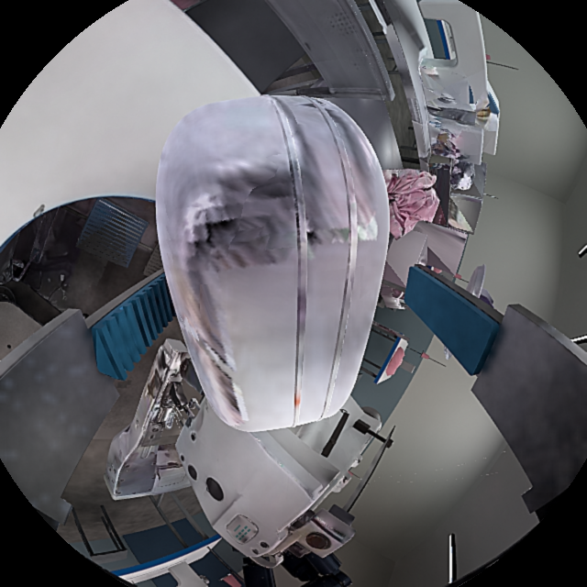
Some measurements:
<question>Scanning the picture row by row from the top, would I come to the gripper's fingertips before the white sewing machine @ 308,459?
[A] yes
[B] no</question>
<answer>[A] yes</answer>
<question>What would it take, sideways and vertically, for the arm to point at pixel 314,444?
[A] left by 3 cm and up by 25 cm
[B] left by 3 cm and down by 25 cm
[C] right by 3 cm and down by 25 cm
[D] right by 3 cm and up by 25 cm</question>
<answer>[C] right by 3 cm and down by 25 cm</answer>
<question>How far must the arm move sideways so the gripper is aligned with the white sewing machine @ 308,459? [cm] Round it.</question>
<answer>right by 1 cm</answer>
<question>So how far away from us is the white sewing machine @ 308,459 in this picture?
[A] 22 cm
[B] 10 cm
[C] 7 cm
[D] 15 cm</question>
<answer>[D] 15 cm</answer>
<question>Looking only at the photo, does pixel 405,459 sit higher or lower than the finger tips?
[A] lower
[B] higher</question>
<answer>[A] lower</answer>
